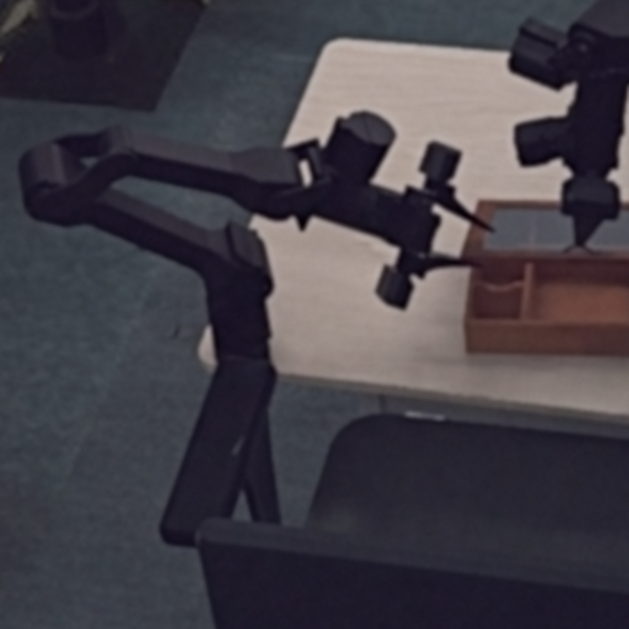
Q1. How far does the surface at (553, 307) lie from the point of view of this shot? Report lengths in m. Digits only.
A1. 2.83

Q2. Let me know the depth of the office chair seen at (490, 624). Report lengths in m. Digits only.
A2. 2.28

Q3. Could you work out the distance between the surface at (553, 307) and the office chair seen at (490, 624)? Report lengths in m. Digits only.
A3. 0.63

